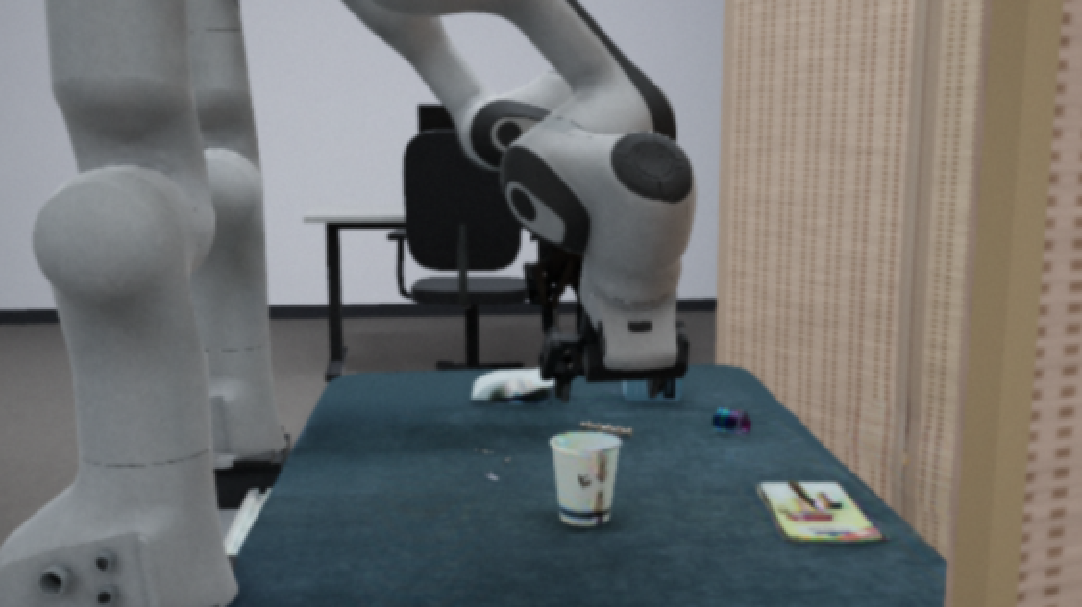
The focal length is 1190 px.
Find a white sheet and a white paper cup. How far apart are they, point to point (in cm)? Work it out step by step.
White sheet: pixel (521, 390), depth: about 181.1 cm
White paper cup: pixel (587, 452), depth: about 125.0 cm
Offset in the image plane: about 11.1 cm
Depth offset = 181.1 - 125.0 = 56.1 cm
Distance = sqrt(offset in the image plane^2 + depth offset^2) = sqrt(11.1^2 + 56.1^2) = 57.2 cm
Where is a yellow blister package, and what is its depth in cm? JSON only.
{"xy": [792, 509], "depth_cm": 132.0}
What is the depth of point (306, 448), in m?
1.568
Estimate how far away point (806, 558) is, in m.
1.193
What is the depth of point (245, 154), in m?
1.514
